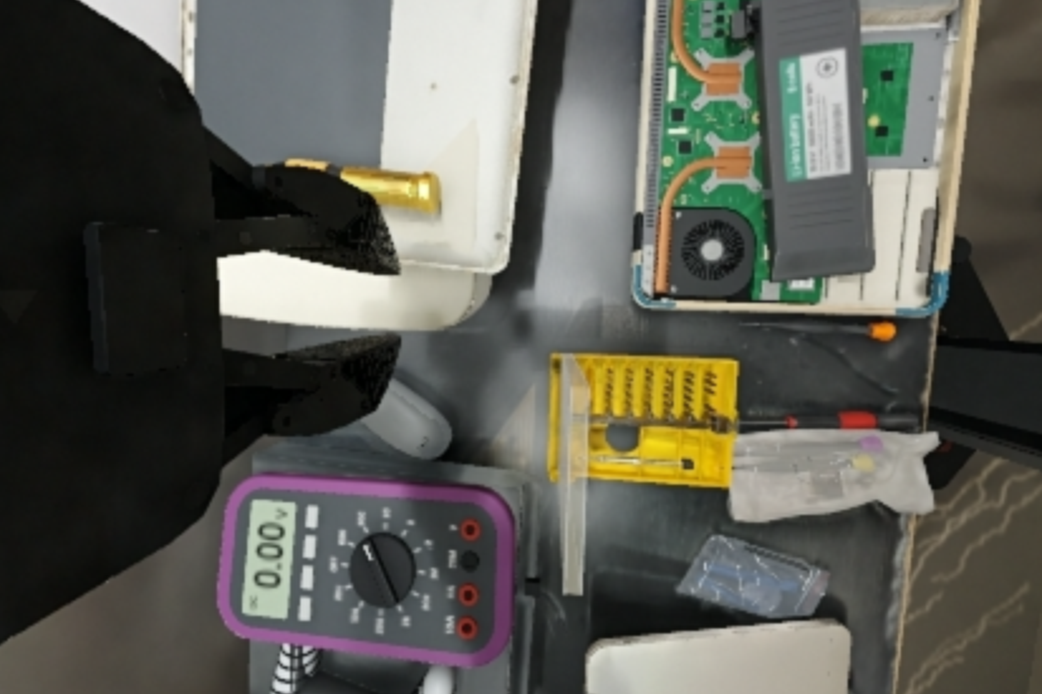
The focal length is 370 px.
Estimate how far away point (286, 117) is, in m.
0.237
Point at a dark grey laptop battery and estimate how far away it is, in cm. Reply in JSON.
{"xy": [798, 150], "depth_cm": 27.8}
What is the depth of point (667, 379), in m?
0.321
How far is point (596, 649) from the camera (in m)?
0.292
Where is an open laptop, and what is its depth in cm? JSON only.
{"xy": [707, 238], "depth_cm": 30.4}
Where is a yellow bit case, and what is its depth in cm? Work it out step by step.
Position in the image: (604, 392)
Endpoints: (550, 473), (731, 478)
Size in the image = sqrt((731 - 550)^2 + (478 - 473)^2) = 181 px
Actual size: about 15.8 cm
Distance from the camera = focal length * actual size / size in the image = 370 * 15.8 / 181 = 32.3 cm
